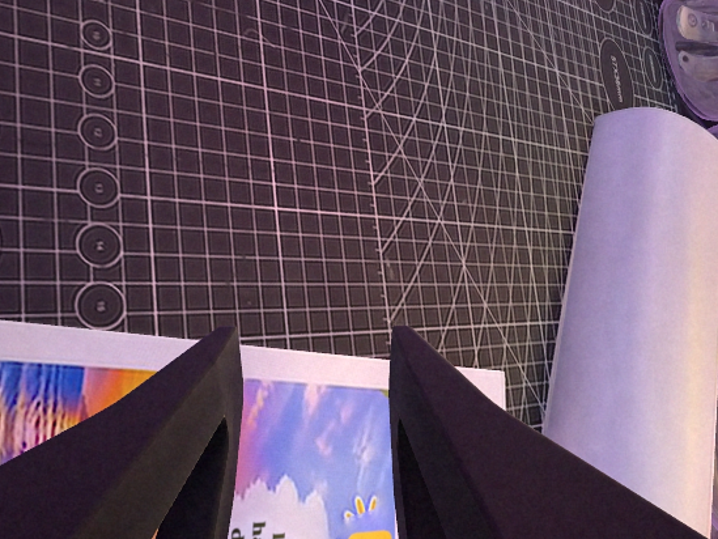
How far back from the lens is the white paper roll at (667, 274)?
32.2 cm
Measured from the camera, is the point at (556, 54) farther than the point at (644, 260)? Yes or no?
yes
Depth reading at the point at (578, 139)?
38.0 cm
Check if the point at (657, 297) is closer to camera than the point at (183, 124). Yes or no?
no
